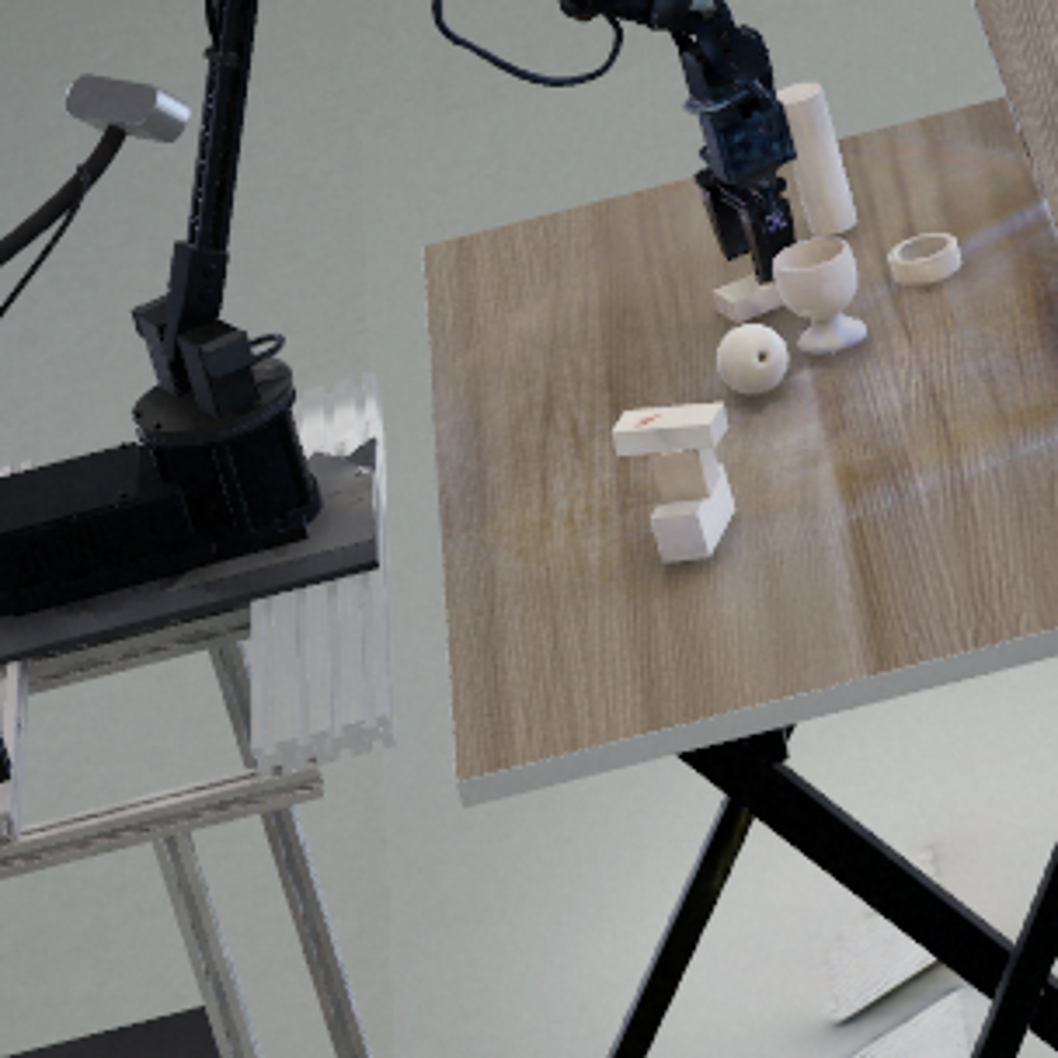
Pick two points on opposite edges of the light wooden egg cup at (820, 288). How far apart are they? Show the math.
Physical size ≈ 7.2 cm
Edge pixels: (804, 240), (841, 350)
Size in the image = √((841 − 804)² + (350 − 240)²) = 116 px
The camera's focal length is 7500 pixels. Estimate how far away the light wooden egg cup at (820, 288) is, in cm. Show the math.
Distance = focal length × physical size / size in the image = 7500 × 7.2 / 116 = 465.5 cm
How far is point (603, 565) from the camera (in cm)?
429.1
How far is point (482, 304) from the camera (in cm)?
469.1
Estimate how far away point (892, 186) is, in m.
4.708
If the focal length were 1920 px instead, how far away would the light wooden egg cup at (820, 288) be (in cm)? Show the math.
Distance = focal length × physical size / size in the image = 1920 × 7.2 / 116 = 119.2 cm
